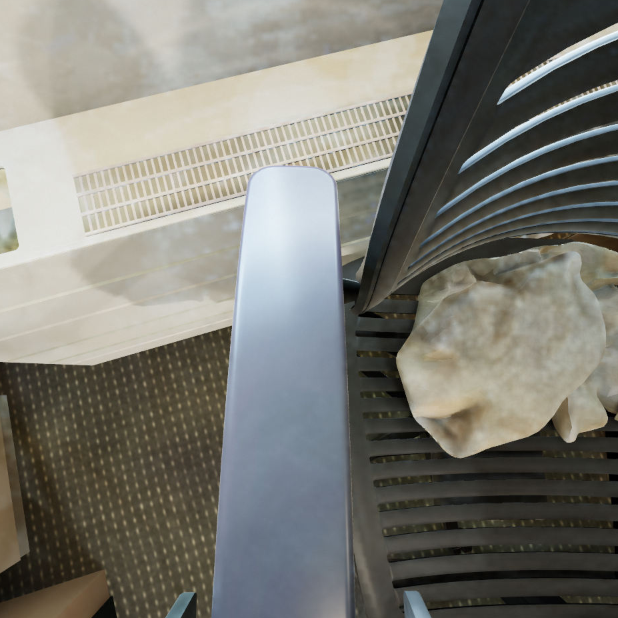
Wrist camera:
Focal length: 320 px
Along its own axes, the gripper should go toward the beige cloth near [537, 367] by 229 millimetres to the right and 108 millimetres up.
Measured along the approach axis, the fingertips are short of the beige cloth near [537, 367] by 161 millimetres.
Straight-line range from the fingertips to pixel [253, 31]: 375 millimetres.
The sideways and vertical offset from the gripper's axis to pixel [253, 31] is 43 millimetres to the left and 369 millimetres up.
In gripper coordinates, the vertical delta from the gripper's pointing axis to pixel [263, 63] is 370 millimetres up.
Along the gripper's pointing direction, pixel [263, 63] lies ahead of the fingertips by 80 millimetres.
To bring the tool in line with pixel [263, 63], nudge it left.
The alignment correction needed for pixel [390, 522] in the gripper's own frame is 89 millimetres to the right and 63 millimetres down.
